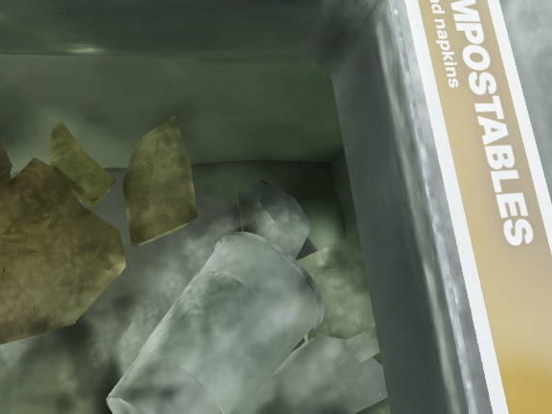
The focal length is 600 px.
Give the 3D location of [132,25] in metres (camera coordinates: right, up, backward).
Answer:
(-0.046, 0.058, -0.196)

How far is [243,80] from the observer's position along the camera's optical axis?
39.0cm

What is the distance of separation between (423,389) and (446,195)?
57 millimetres

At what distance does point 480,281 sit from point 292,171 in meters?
0.36

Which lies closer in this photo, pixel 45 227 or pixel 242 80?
pixel 45 227

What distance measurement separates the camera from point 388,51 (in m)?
0.18

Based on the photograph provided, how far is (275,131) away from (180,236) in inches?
4.29

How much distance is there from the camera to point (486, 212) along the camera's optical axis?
0.16 metres

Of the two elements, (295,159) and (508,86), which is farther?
(295,159)

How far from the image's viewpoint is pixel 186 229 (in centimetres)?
42.8

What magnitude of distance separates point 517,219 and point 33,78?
0.971 ft

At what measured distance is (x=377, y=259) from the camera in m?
0.20

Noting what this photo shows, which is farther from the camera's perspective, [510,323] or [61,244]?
[61,244]

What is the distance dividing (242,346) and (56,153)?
14.7cm

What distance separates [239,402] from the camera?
35.2cm

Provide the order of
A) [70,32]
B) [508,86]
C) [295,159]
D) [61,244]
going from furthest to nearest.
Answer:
[295,159] → [61,244] → [70,32] → [508,86]

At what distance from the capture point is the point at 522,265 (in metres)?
0.16

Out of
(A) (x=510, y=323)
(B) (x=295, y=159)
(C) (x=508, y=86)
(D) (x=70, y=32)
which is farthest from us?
(B) (x=295, y=159)

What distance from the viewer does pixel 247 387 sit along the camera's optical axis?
0.35 m

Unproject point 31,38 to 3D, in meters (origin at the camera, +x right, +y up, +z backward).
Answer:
(-0.078, 0.054, -0.197)

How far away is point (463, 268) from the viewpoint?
15.6 centimetres

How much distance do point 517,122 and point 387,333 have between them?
0.255ft

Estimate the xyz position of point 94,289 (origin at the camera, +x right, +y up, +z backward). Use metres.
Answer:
(-0.090, -0.041, -0.305)
